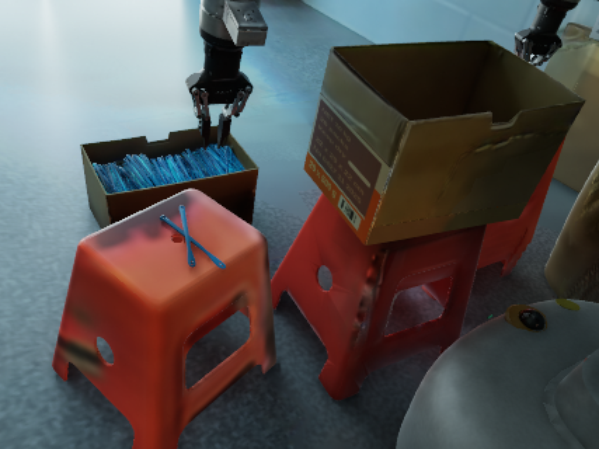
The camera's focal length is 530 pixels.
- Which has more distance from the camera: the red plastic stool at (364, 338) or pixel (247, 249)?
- The red plastic stool at (364, 338)
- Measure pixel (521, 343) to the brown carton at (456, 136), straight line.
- 13.2 inches
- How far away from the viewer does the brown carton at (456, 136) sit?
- 28.8 inches
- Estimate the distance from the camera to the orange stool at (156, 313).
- 27.0 inches
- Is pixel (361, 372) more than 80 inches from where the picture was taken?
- No
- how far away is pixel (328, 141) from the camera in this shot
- 33.1 inches
